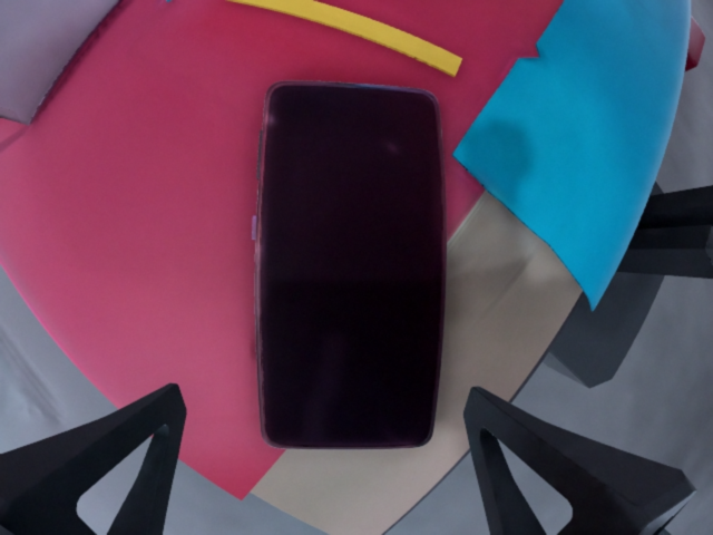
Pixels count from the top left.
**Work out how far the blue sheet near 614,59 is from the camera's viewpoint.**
Around 5.9 in.

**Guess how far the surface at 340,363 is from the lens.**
Around 5.5 in.

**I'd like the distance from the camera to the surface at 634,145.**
Around 6.0 in.

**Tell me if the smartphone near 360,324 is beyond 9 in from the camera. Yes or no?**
No.

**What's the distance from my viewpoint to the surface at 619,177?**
Around 6.0 in.

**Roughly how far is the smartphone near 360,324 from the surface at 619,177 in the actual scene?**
Around 6.7 in.

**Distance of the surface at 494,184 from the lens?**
Around 5.8 in.

